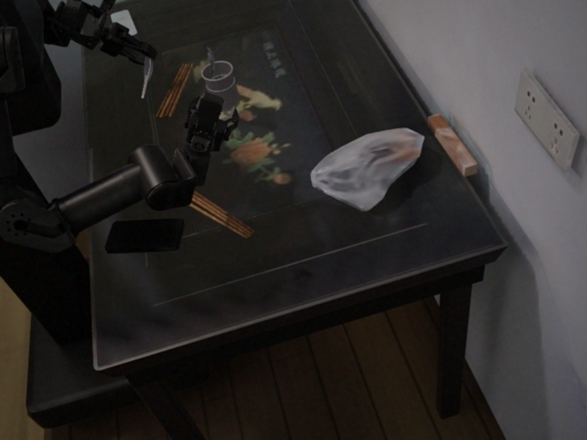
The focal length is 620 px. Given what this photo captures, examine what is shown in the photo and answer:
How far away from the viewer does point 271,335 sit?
1.320 m

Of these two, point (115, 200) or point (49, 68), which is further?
point (49, 68)

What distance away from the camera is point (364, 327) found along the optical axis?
213.3cm

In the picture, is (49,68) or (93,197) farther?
(49,68)

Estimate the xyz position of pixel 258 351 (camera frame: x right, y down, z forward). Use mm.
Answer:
(-119, 448, 2132)

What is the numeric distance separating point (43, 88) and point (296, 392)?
120.3 centimetres

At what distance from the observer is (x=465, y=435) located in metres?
1.842

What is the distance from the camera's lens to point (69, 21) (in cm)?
156.8

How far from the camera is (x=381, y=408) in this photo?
6.350 feet

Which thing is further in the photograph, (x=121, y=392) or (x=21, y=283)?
(x=121, y=392)

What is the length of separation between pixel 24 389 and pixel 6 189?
50.22 inches

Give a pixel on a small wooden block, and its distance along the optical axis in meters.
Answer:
[451, 142], 1.424 meters

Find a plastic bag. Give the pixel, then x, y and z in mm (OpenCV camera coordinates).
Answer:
(341,171), at (108, -109, 1407)

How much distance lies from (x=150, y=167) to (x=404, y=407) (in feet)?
3.840

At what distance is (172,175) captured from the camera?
1205mm

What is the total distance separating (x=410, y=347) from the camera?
6.746 ft

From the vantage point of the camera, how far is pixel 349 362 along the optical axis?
2054mm

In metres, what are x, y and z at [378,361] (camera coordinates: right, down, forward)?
(0.279, 0.464, 2.040)

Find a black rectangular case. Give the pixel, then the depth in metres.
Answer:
(163,238), 1.374 metres

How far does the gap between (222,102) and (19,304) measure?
1595 mm
